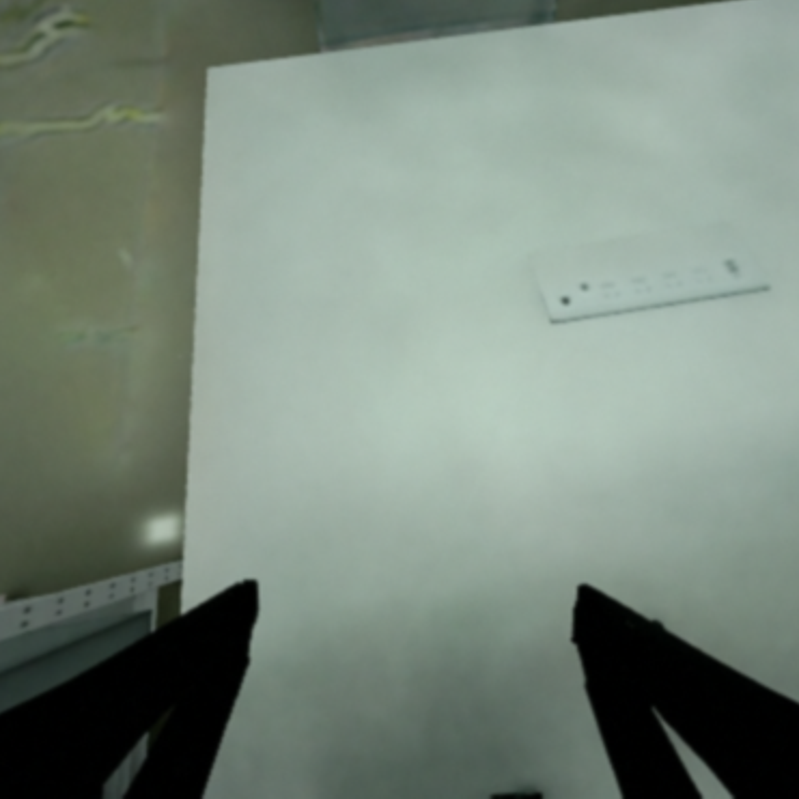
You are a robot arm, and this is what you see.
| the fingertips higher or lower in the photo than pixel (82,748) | Higher. |
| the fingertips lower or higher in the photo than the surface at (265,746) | Higher. |
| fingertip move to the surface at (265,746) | Left 13 centimetres, down 30 centimetres, forward 15 centimetres. |
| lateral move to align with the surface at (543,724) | Right 12 centimetres. |
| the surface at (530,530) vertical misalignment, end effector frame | Down 15 centimetres. |
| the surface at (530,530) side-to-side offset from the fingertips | Right 12 centimetres. |
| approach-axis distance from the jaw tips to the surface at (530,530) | 24 centimetres. |
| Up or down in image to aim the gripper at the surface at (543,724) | Down. |
